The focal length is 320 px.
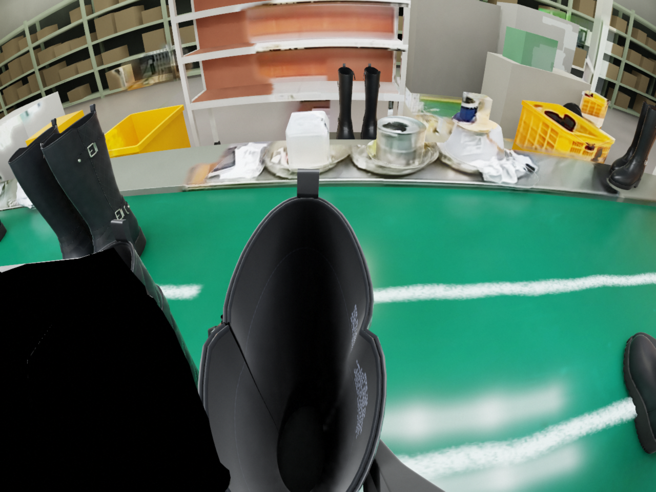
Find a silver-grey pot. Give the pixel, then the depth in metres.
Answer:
(393,154), 0.819 metres

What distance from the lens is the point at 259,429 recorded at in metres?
0.160

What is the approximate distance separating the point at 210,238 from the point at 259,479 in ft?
2.029

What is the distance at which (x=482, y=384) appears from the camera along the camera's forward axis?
422 mm

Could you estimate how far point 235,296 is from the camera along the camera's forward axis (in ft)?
0.416

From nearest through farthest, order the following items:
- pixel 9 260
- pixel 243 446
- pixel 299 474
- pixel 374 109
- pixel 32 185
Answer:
pixel 243 446 → pixel 299 474 → pixel 32 185 → pixel 9 260 → pixel 374 109

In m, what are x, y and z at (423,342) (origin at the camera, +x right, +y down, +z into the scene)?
(0.153, 0.155, 0.486)

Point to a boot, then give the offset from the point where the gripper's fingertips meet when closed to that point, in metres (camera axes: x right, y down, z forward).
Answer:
(68,154), offset (-0.433, -0.233, 0.298)

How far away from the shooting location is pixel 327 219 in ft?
0.548

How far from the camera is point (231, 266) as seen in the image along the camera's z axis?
0.617m

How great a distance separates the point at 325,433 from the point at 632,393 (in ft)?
1.853

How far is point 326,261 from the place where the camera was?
18.5cm

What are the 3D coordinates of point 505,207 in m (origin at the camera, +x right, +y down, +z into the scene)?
(0.467, -0.100, 0.751)

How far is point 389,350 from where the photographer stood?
47.7 centimetres

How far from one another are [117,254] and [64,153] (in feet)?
1.979

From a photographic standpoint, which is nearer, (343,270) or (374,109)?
(343,270)

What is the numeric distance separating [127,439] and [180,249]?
28.13 inches

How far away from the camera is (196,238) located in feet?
2.235

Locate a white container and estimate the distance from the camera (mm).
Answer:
(311, 128), 748 mm

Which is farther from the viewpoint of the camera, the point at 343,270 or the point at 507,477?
the point at 507,477
